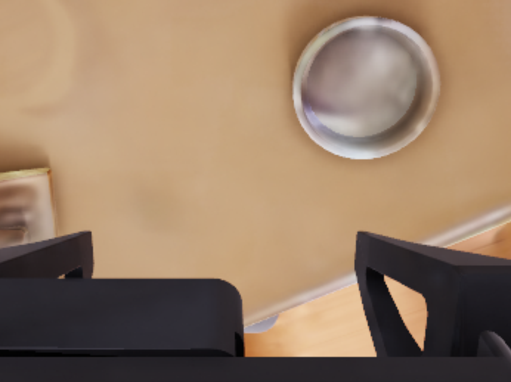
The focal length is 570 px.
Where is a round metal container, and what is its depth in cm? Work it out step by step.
Location: (358, 96)
Edges: (292, 87), (439, 87)
Apparent size = 439 - 292 = 147 px
Real size ~ 8.2 cm
Distance = focal length * real size / apparent size = 570 * 8.2 / 147 = 31.8 cm
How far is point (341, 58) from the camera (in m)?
0.330
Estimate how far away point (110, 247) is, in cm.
37.5
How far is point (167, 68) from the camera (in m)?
0.338
